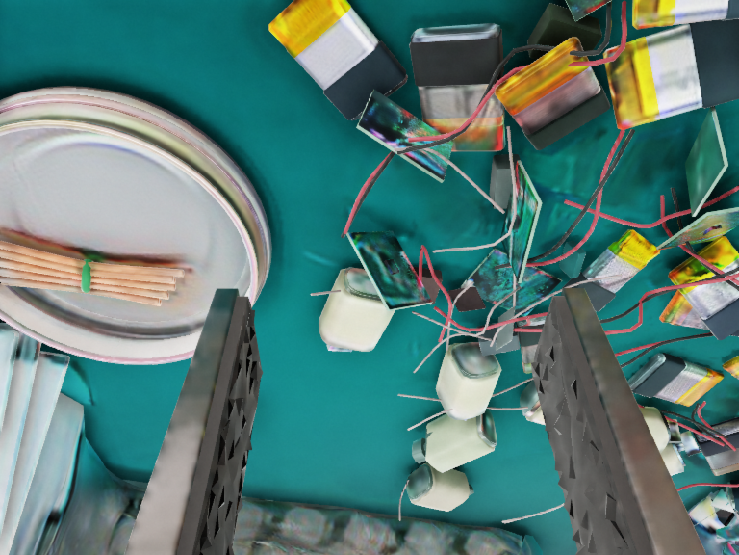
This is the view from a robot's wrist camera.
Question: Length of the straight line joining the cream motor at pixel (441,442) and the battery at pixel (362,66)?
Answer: 5.8 in

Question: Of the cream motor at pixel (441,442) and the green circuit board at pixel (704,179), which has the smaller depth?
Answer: That would be the green circuit board.

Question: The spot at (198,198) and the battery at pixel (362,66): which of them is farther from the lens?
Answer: The spot at (198,198) lies farther out.

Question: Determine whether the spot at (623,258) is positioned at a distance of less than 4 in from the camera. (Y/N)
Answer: N.

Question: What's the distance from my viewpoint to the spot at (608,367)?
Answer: The spot at (608,367) sits about 3.9 in away.

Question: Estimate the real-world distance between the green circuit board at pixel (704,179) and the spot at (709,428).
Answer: ~5.2 in

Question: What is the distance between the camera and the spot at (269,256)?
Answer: Estimated at 7.3 in.

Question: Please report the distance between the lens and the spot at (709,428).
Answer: About 9.5 in from the camera.

